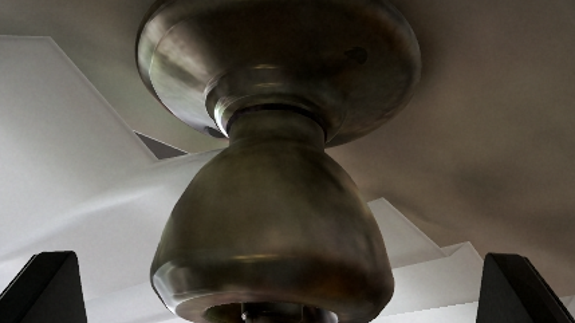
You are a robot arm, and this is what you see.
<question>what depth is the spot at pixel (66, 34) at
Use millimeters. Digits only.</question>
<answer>124</answer>
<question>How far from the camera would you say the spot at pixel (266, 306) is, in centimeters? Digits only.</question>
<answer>10.4</answer>
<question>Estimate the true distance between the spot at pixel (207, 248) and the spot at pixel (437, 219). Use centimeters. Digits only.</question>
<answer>14.7</answer>
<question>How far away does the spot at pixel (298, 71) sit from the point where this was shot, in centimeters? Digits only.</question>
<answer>11.6</answer>
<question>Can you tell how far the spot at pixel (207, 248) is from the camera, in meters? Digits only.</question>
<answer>0.092</answer>
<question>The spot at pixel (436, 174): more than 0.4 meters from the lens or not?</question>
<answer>Nope</answer>
